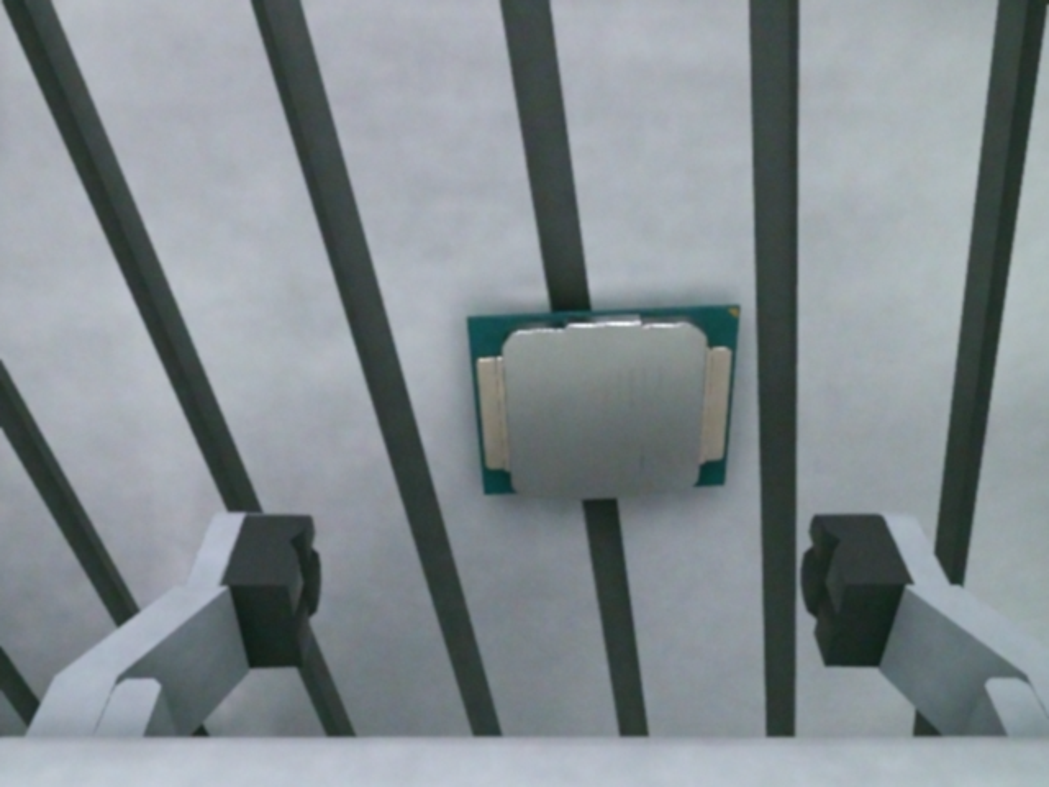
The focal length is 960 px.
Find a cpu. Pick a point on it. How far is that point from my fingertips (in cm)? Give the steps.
Where the fingertips would meet: pixel (561, 537), depth ~ 15.5 cm
Cpu: pixel (610, 418), depth ~ 19.7 cm
Forward = object depth - fingertip depth = 19.7 - 15.5 = 4.2 cm
Right of the fingertips ~ 1.2 cm
Down from the fingertips ~ -1.8 cm
Straight-line distance = sqrt(forward**2 + right**2 + down**2) = sqrt(4.2**2 + 1.2**2 + (-1.8)**2) = 4.7 cm
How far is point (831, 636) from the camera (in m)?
0.141
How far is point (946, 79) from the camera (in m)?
0.164
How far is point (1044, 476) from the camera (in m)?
0.214
